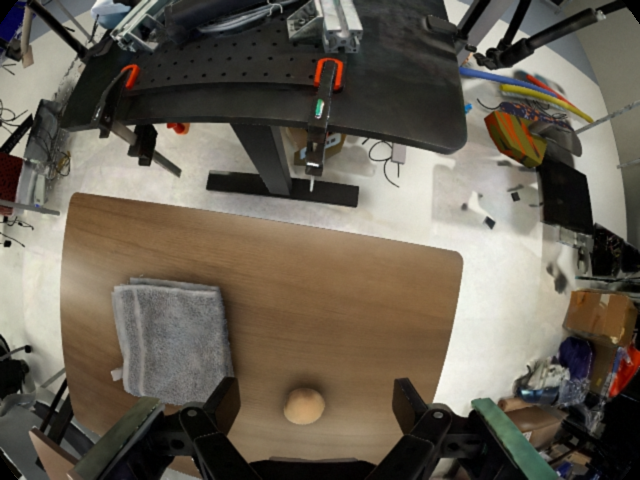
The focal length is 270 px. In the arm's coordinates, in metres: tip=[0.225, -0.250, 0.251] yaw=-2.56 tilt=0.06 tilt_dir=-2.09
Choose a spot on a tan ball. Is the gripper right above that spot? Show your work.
Tan ball: pixel (296, 407)
Going straight down, the gripper lands at: (311, 318)
Offset right in the image ≈ -0.020 m
Offset up in the image ≈ -0.107 m
Image right, in the arm's axes = (cos(yaw), sin(yaw)) = (cos(-2.56), sin(-2.56)) = (-0.836, -0.549)
Image up, in the arm's axes = (-sin(yaw), cos(yaw)) = (0.549, -0.836)
Move = offset right × image right + offset up × image up = -0.020 × (-0.836, -0.549) + (-0.107) × (0.549, -0.836) = (-0.042, 0.100) m
New position = tip + move = (0.225, -0.250) + (-0.042, 0.100) = (0.183, -0.150) m
Distance to move = √((-0.042)² + 0.100²) = 0.108 m
Lined up (within 0.02 m)? 0.108 ≥ 0.02, so no
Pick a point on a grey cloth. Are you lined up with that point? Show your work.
Grey cloth: pixel (193, 329)
Going straight down, the gripper lands at: (311, 318)
Offset right in the image ≈ -0.144 m
Offset up in the image ≈ -0.014 m
Image right, in the arm's axes = (cos(yaw), sin(yaw)) = (cos(-2.56), sin(-2.56)) = (-0.836, -0.549)
Image up, in the arm's axes = (-sin(yaw), cos(yaw)) = (0.549, -0.836)
Move = offset right × image right + offset up × image up = -0.144 × (-0.836, -0.549) + (-0.014) × (0.549, -0.836) = (0.113, 0.091) m
New position = tip + move = (0.225, -0.250) + (0.113, 0.091) = (0.338, -0.159) m
Distance to move = √(0.113² + 0.091²) = 0.145 m
Lined up (within 0.02 m)? 0.145 ≥ 0.02, so no
